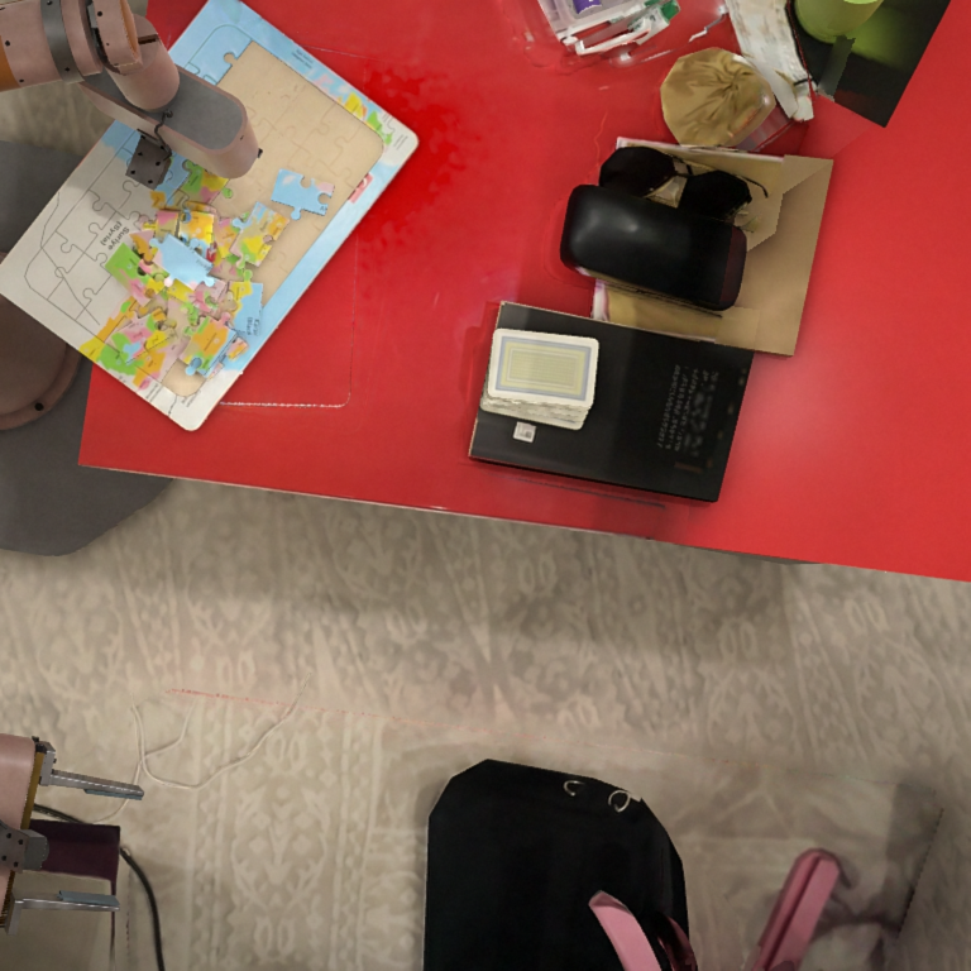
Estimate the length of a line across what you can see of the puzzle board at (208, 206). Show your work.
True span ≈ 32.7 cm
Edges: (90, 359), (321, 62)
Apparent span = √((321 - 90)² + (359 - 62)²) = 376 px
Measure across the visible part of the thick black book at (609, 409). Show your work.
True span ≈ 13.7 cm
Edges: (595, 482), (627, 326)
Apparent span = √((627 - 595)² + (482 - 326)²) = 159 px
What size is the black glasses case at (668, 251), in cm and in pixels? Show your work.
True span ≈ 15.7 cm
Edges: (564, 222), (743, 272)
Apparent span = √((743 - 564)² + (272 - 222)²) = 186 px
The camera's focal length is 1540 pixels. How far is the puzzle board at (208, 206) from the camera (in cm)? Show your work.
Distance from the camera = focal length × true span / apparent span = 1540 × 32.7 / 376 = 133.9 cm
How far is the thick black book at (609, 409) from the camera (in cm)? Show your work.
Distance from the camera = focal length × true span / apparent span = 1540 × 13.7 / 159 = 132.7 cm
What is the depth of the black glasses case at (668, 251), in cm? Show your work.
Distance from the camera = focal length × true span / apparent span = 1540 × 15.7 / 186 = 130.0 cm
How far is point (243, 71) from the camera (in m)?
1.34
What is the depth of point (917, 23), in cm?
135.7
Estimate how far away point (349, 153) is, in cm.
134.0
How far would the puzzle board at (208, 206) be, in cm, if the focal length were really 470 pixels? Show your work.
Distance from the camera = focal length × true span / apparent span = 470 × 32.7 / 376 = 40.9 cm
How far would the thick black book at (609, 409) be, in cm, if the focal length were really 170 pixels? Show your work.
Distance from the camera = focal length × true span / apparent span = 170 × 13.7 / 159 = 14.6 cm
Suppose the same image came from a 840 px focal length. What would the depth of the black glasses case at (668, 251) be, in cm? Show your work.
Distance from the camera = focal length × true span / apparent span = 840 × 15.7 / 186 = 70.9 cm
